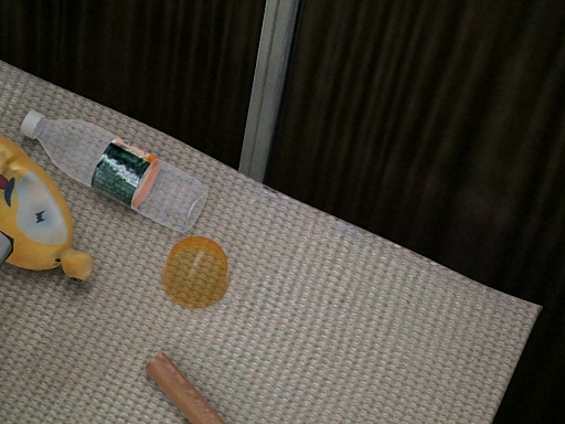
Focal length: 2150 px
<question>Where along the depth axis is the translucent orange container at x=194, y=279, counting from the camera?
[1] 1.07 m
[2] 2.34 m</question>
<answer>[2] 2.34 m</answer>
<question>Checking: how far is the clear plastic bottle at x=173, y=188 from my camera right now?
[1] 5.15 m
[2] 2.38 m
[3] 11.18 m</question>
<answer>[2] 2.38 m</answer>
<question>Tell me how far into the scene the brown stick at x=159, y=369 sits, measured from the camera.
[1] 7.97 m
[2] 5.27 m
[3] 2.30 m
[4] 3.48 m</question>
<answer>[3] 2.30 m</answer>
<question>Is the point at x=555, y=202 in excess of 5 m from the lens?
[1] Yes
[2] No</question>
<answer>[2] No</answer>
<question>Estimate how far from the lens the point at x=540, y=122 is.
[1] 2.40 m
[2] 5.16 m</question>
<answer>[1] 2.40 m</answer>
